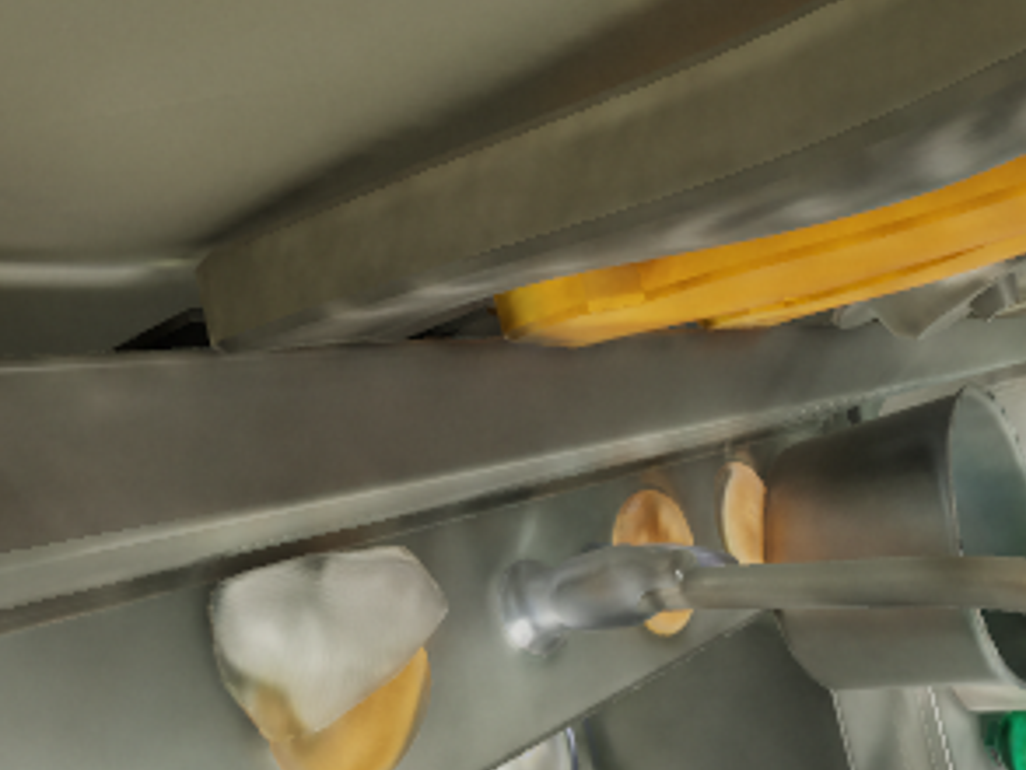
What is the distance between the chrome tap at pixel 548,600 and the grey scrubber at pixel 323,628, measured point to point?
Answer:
4.5 inches
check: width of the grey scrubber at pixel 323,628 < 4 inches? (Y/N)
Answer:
Y
